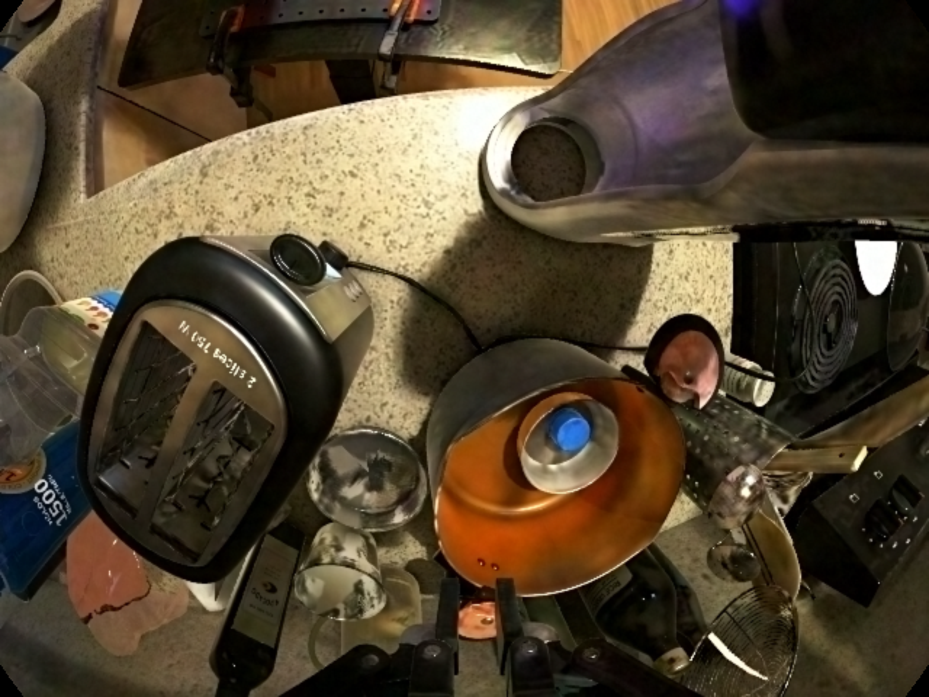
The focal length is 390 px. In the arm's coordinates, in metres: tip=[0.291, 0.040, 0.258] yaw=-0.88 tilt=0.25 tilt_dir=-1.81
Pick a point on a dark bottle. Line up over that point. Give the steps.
Dark bottle: at (649, 616)
Spot straight below the gripper: (430, 384)
Error right in the picture: about 0.178 m
Error up in the picture: about -0.177 m
Picture right, in the arm's axes = (cos(yaw), sin(yaw)) = (cos(-0.88), sin(-0.88)) = (0.637, -0.771)
Picture up, in the arm's axes = (-sin(yaw), cos(yaw)) = (0.771, 0.637)
Move = error right * picture right + error up * picture up = 0.178 * (0.637, -0.771) + (-0.177) * (0.771, 0.637) = (-0.023, -0.250) m
Target = tip + move = (0.291, 0.040) + (-0.023, -0.250) = (0.268, -0.210) m
Distance to move = sqrt((-0.023)^2 + (-0.250)^2) = 0.251 m
Lined up before moving (within 0.02 m)? 0.251 >= 0.02, so no
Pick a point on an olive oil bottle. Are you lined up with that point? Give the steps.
Olive oil bottle: at (267, 604)
Spot straight below the gripper: (430, 384)
Error right in the picture: about -0.175 m
Error up in the picture: about -0.173 m
Picture right, in the arm's axes = (cos(yaw), sin(yaw)) = (cos(-0.88), sin(-0.88)) = (0.637, -0.771)
Picture up, in the arm's axes = (-sin(yaw), cos(yaw)) = (0.771, 0.637)
Move = error right * picture right + error up * picture up = -0.175 * (0.637, -0.771) + (-0.173) * (0.771, 0.637) = (-0.245, 0.025) m
Target = tip + move = (0.291, 0.040) + (-0.245, 0.025) = (0.046, 0.065) m
Distance to move = sqrt((-0.245)^2 + 0.025^2) = 0.246 m
Lined up (within 0.02 m)? 0.246 >= 0.02, so no
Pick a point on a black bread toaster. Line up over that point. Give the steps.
Black bread toaster: at (201, 382)
Spot straight below the gripper: (430, 384)
Error right in the picture: about -0.128 m
Error up in the picture: about 0.076 m
Picture right, in the arm's axes = (cos(yaw), sin(yaw)) = (cos(-0.88), sin(-0.88)) = (0.637, -0.771)
Picture up, in the arm's axes = (-sin(yaw), cos(yaw)) = (0.771, 0.637)
Move = error right * picture right + error up * picture up = -0.128 * (0.637, -0.771) + 0.076 * (0.771, 0.637) = (-0.023, 0.147) m
Target = tip + move = (0.291, 0.040) + (-0.023, 0.147) = (0.268, 0.187) m
Distance to move = sqrt((-0.023)^2 + 0.147^2) = 0.149 m
Lined up before moving (within 0.02 m)? 0.149 >= 0.02, so no
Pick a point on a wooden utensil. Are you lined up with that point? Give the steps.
Wooden utensil: at (793, 462)
Spot straight below the gripper: (430, 384)
Error right in the picture: about 0.273 m
Error up in the picture: about -0.015 m
Picture right, in the arm's axes = (cos(yaw), sin(yaw)) = (cos(-0.88), sin(-0.88)) = (0.637, -0.771)
Picture up, in the arm's axes = (-sin(yaw), cos(yaw)) = (0.771, 0.637)
Move = error right * picture right + error up * picture up = 0.273 * (0.637, -0.771) + (-0.015) * (0.771, 0.637) = (0.162, -0.220) m
Target = tip + move = (0.291, 0.040) + (0.162, -0.220) = (0.453, -0.180) m
Distance to move = sqrt(0.162^2 + (-0.220)^2) = 0.273 m
Lined up (within 0.02 m)? 0.273 >= 0.02, so no
